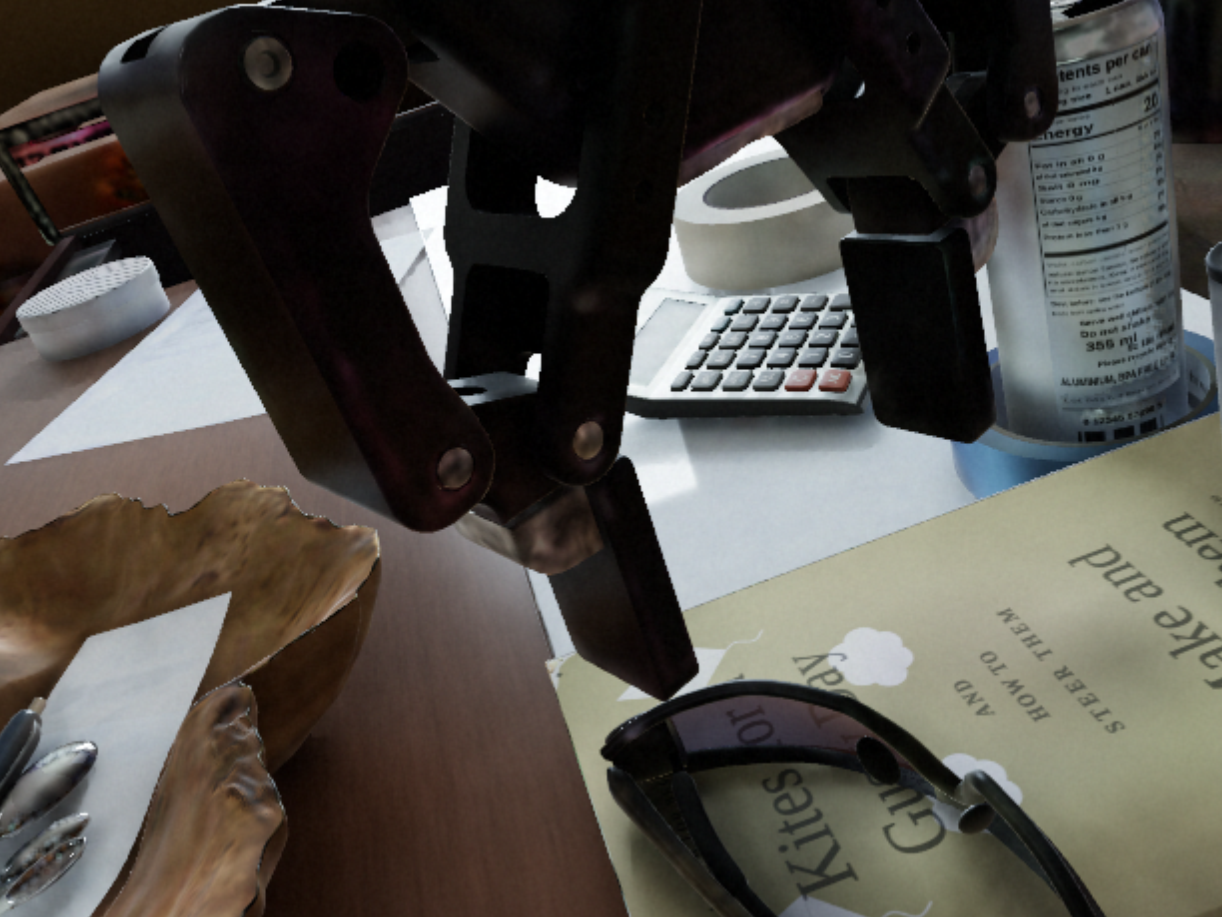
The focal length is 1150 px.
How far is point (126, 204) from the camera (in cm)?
164.9
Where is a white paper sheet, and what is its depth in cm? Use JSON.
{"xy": [202, 378], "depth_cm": 74.7}
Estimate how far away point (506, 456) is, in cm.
14.0
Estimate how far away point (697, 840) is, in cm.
24.9
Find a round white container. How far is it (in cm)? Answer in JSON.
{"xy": [152, 302], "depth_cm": 89.9}
